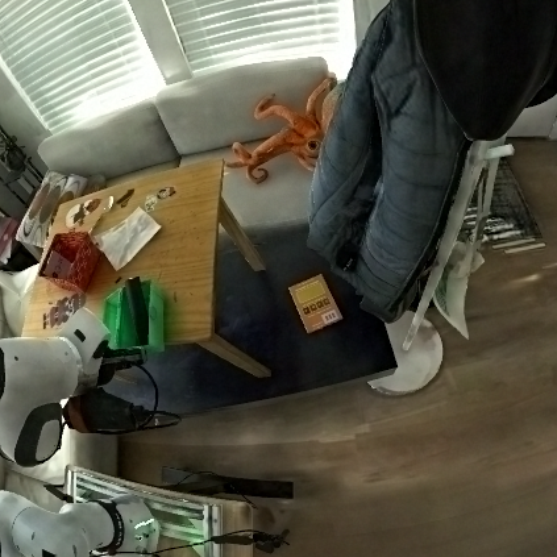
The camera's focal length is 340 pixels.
Q1. what is distance of the white coat stand at (x=424, y=358) to the camera
A1. 138.9 cm

Q2. At what distance from the camera does the blue jacket at (x=390, y=92) appear?
A2. 42.2 cm

Q3. Say whether the bag at (x=454, y=310) sits closer to the lens than the spot at (x=287, y=379) does.
A3. yes

